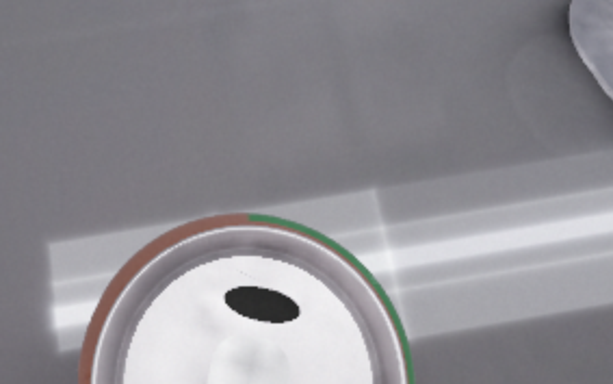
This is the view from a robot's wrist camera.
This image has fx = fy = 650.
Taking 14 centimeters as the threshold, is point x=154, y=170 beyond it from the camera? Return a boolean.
true

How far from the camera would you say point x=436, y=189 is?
approximately 25.3 centimeters

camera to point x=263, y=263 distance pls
approximately 12.0 centimeters

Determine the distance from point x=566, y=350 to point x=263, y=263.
approximately 16.3 centimeters

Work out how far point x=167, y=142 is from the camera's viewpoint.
approximately 24.6 centimeters

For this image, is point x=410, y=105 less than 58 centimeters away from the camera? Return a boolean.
true

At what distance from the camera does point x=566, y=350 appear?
approximately 24.3 centimeters

